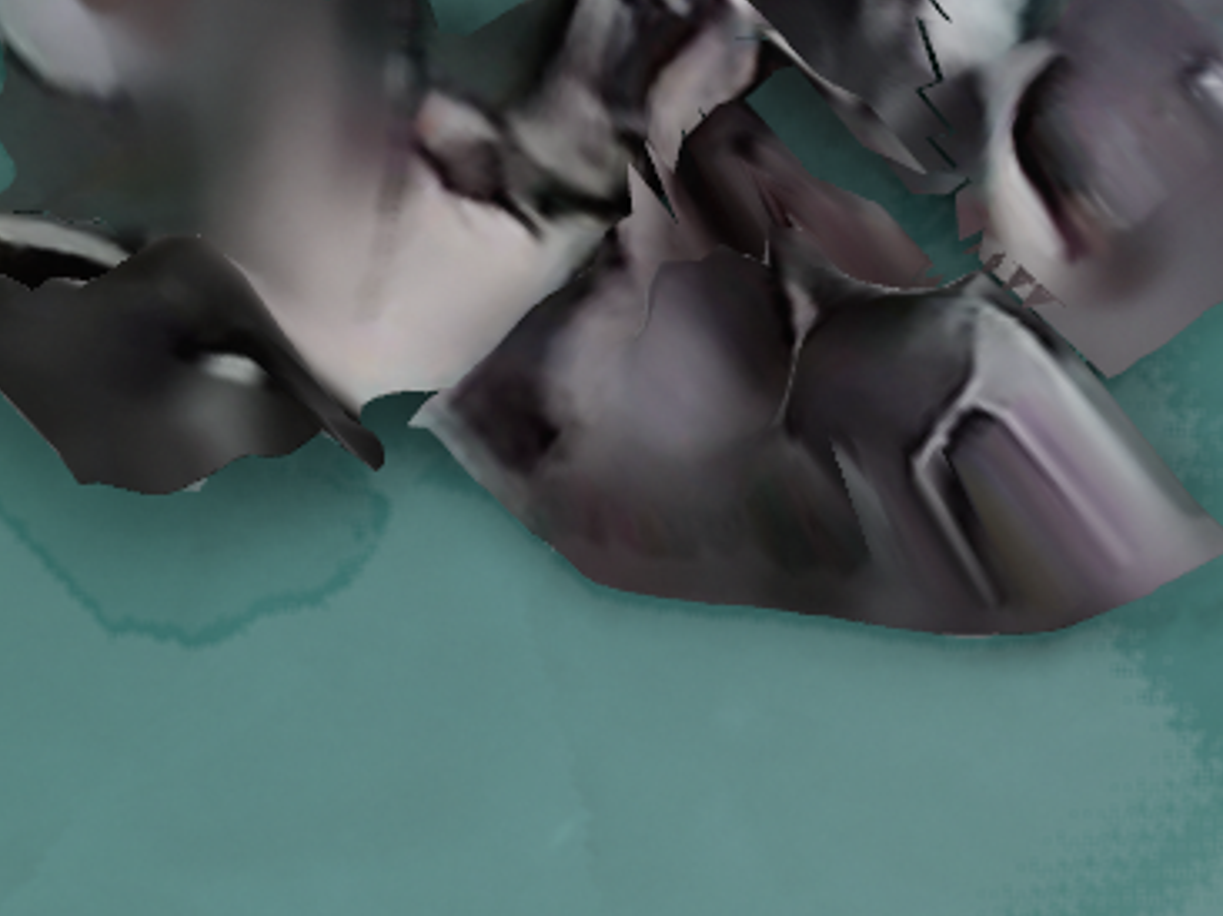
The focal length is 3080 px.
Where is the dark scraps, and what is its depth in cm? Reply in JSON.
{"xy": [673, 459], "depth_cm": 36.6}
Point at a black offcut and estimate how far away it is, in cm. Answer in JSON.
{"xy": [78, 325], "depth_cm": 34.9}
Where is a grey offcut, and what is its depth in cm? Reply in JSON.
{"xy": [1091, 178], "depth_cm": 39.2}
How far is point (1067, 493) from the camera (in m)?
0.367
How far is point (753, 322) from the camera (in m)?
0.367
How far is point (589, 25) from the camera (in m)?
0.383
